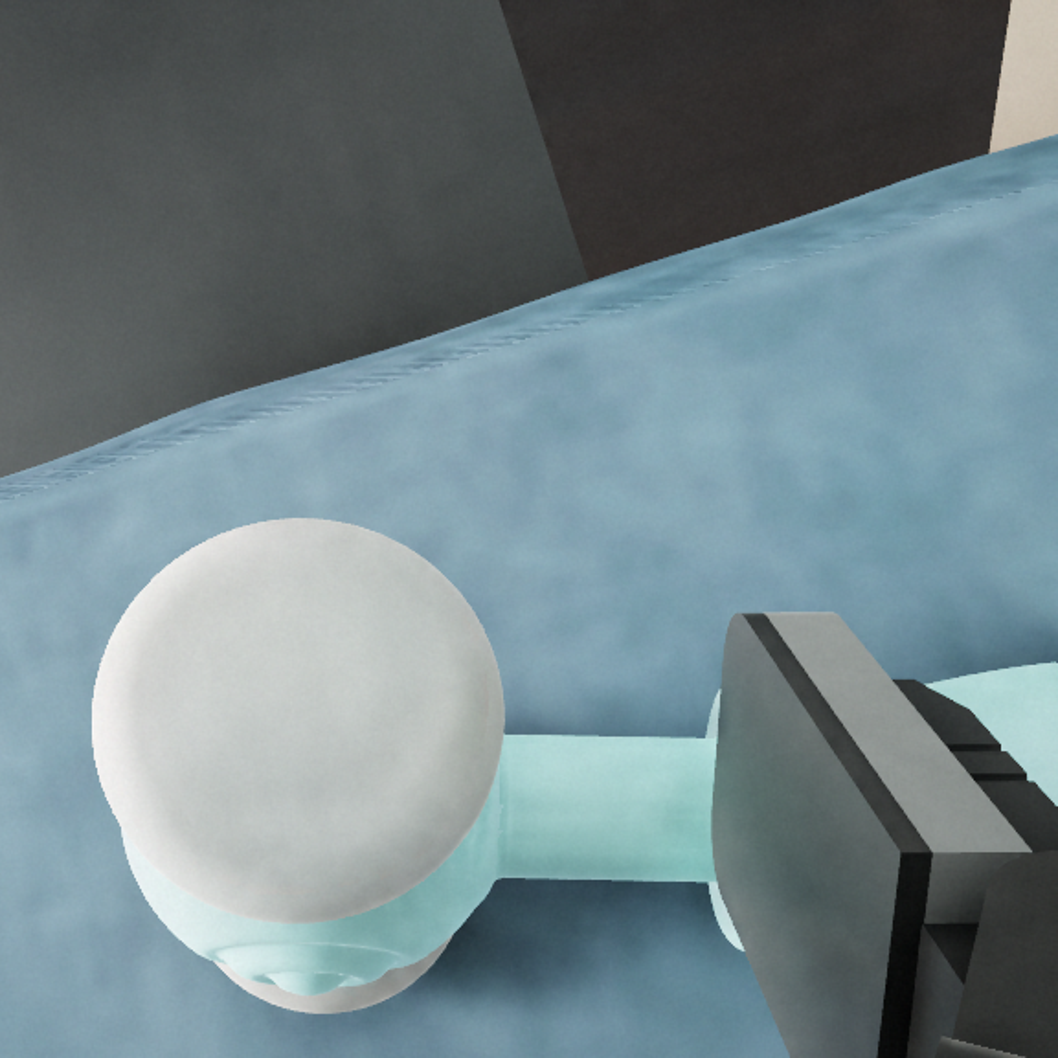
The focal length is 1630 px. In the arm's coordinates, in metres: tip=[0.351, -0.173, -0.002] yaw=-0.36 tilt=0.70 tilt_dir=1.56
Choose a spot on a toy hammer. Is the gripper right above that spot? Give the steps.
Toy hammer: pixel (291, 667)
Spot straight below the gripper: (344, 769)
Error right in the picture ≈ -0.005 m
Error up in the picture ≈ 0.008 m
Picture right, in the arm's axes = (cos(yaw), sin(yaw)) = (cos(-0.36), sin(-0.36)) = (0.936, -0.352)
Picture up, in the arm's axes = (-sin(yaw), cos(yaw)) = (0.352, 0.936)
Move = error right × picture right + error up × picture up = -0.005 × (0.936, -0.352) + 0.008 × (0.352, 0.936) = (-0.002, 0.009) m
Goal = tip + move = (0.351, -0.173) + (-0.002, 0.009) = (0.349, -0.164) m
Distance to move = √((-0.002)² + 0.009²) = 0.009 m
Lined up (within 0.02 m)? 0.009 < 0.02, so yes
